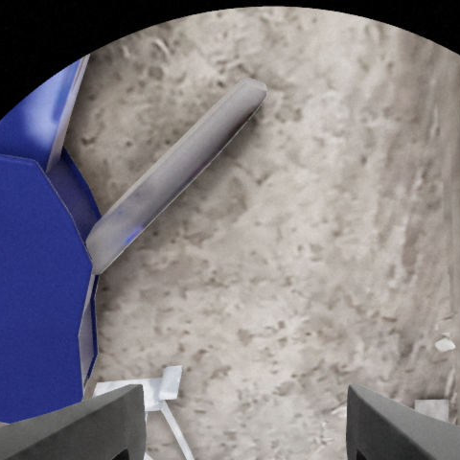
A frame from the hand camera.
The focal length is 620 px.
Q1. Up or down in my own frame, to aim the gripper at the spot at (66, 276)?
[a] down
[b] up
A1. a

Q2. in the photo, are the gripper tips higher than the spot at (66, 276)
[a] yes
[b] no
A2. b

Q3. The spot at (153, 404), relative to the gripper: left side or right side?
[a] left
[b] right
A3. a

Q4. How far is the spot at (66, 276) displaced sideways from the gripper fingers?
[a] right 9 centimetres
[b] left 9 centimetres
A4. b

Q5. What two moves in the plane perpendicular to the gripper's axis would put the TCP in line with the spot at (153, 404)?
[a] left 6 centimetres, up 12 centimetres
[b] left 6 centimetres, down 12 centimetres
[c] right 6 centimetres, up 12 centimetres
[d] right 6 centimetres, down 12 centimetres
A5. b

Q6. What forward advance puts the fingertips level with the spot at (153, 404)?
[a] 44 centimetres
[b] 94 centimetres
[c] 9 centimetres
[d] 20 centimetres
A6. d

